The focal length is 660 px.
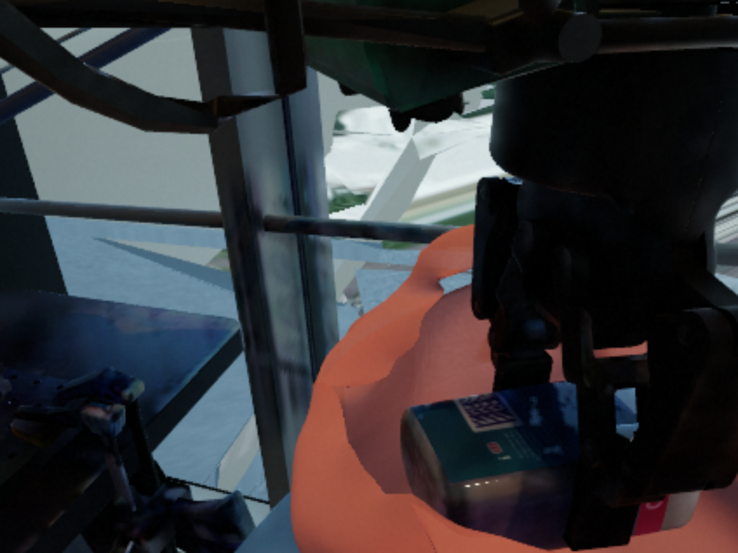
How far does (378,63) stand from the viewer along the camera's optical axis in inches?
4.38

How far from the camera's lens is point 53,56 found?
72mm

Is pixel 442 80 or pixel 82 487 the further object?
pixel 82 487

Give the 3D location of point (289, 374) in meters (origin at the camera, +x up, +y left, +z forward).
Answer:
(-0.208, 0.169, 1.378)

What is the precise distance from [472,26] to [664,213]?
0.11 metres

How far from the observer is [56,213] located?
1.34 meters

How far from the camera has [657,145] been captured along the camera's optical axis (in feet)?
0.57

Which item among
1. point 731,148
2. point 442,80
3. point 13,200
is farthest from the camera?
point 13,200

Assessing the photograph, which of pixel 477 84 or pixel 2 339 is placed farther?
pixel 2 339

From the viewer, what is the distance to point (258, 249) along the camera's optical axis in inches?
46.81

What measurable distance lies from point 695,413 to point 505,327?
0.321 feet

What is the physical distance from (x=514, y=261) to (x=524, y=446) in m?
0.07

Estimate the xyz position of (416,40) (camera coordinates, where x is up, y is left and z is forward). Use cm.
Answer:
(3.3, -0.6, 9.6)

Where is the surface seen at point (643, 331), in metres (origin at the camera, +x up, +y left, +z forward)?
(-0.017, -0.081, 0.206)

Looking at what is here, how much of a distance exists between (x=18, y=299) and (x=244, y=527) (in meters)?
0.41

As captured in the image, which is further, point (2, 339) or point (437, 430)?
point (2, 339)

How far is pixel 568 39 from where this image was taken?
85mm

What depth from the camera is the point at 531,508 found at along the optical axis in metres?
0.22

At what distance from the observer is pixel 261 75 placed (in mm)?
1144

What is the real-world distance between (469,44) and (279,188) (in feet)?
3.86

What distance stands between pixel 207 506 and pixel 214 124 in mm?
399

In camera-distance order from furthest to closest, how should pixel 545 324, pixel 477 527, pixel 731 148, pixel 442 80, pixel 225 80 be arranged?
pixel 225 80 → pixel 545 324 → pixel 477 527 → pixel 731 148 → pixel 442 80

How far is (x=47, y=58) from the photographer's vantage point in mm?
72
